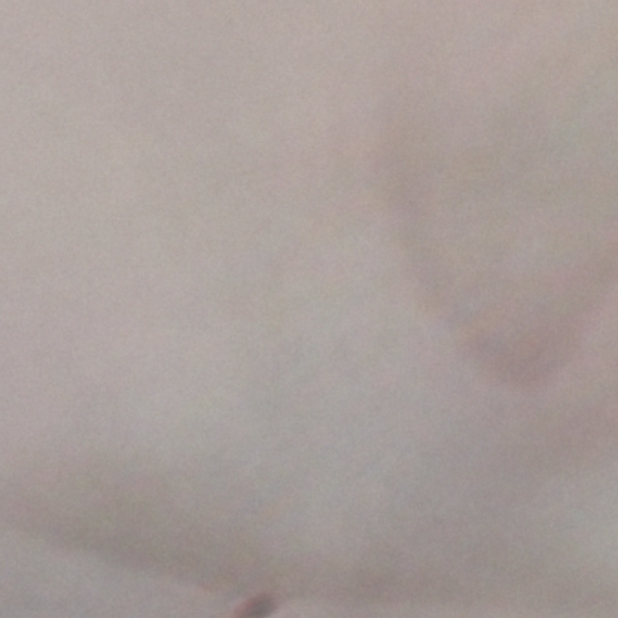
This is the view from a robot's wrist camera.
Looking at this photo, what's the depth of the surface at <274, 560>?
around 4.2 inches
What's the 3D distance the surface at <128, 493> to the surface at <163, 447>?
around 0.3 inches
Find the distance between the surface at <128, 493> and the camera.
around 3.8 inches
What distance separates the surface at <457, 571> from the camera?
around 4.3 inches
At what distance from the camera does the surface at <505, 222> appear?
around 3.3 inches
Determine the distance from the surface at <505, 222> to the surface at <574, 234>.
around 0.3 inches
